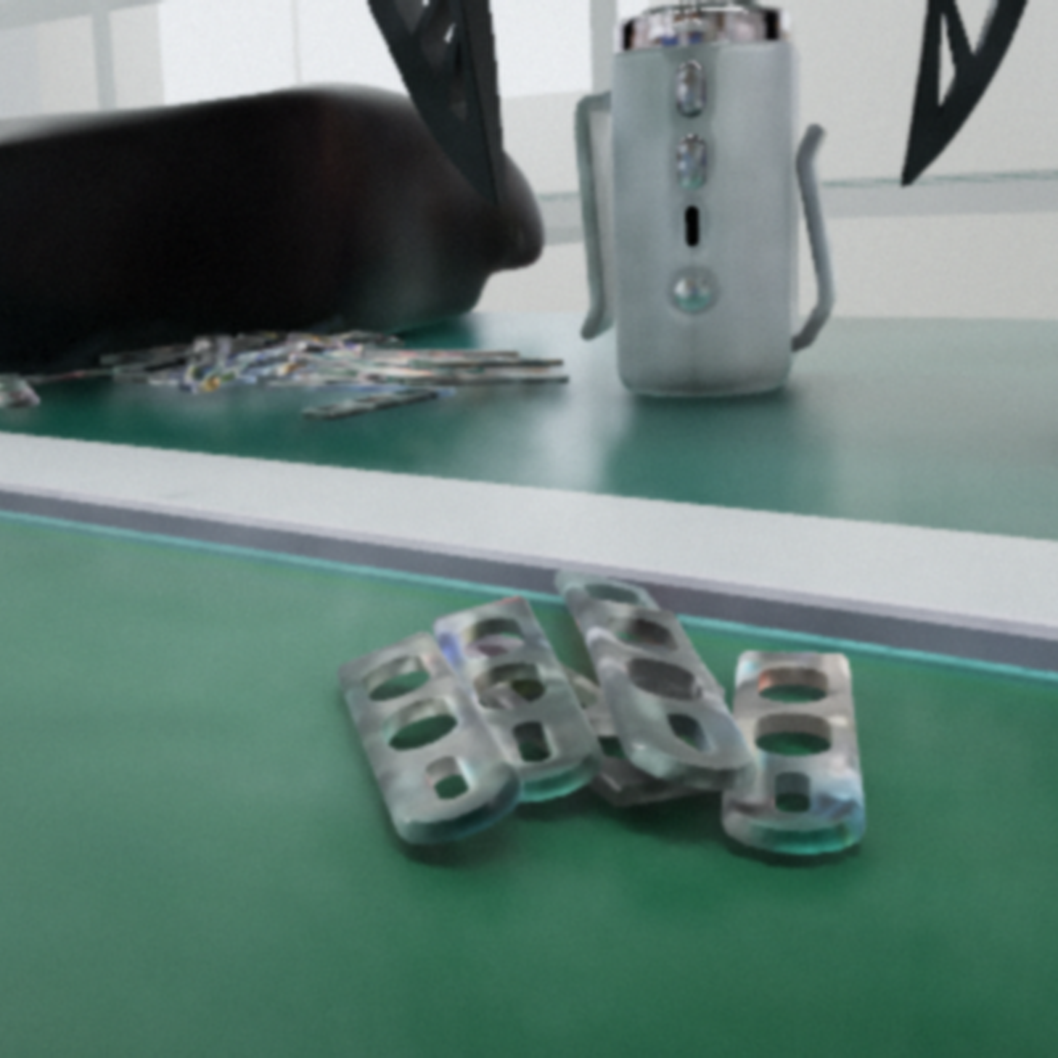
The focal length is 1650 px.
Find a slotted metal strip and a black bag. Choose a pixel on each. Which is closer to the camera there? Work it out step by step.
Slotted metal strip: pixel (427, 810), depth: about 12.3 cm
Black bag: pixel (249, 183), depth: about 47.0 cm
Comparison: 12.3 < 47.0
Closer to the camera: slotted metal strip
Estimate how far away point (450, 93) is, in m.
0.37
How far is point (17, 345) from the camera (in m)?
0.45
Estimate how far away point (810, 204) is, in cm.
36.0
